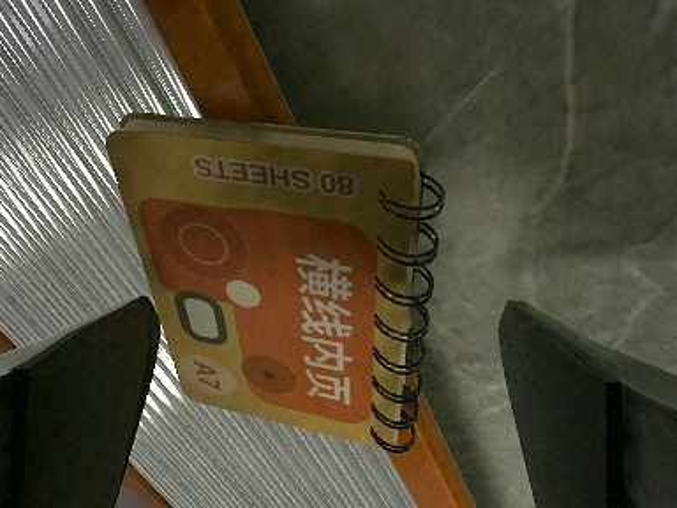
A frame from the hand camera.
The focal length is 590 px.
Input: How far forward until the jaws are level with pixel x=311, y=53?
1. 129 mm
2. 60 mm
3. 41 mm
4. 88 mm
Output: 3
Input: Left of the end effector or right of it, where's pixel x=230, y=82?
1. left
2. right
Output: 1
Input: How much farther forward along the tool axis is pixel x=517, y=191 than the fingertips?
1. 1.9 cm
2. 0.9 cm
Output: 1
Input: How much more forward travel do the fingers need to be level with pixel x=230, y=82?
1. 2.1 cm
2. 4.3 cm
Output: 1
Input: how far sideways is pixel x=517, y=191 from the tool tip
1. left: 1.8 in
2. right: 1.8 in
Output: 2
